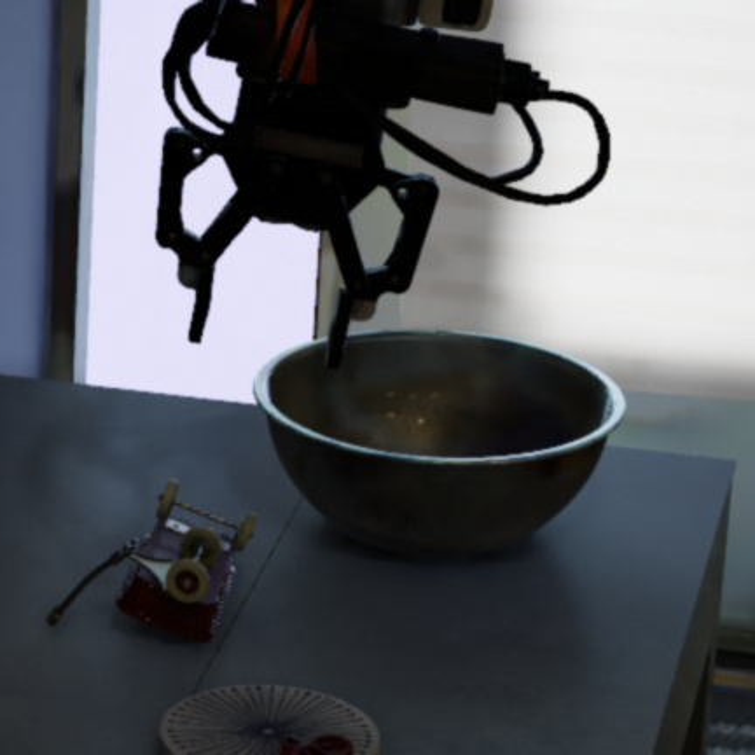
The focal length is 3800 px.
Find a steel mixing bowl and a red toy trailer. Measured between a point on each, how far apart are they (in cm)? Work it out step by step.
Steel mixing bowl: at (388, 432), depth ≈ 210.2 cm
Red toy trailer: at (186, 595), depth ≈ 186.8 cm
Offset in the image plane ≈ 14.1 cm
Depth offset = 210.2 − 186.8 = 23.4 cm
Straight-line distance = √(offset in the image plane² + depth offset²) = √(14.1² + 23.4²) = 27.3 cm
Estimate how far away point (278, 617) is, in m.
1.924
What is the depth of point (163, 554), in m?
1.921
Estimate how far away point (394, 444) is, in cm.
210.1
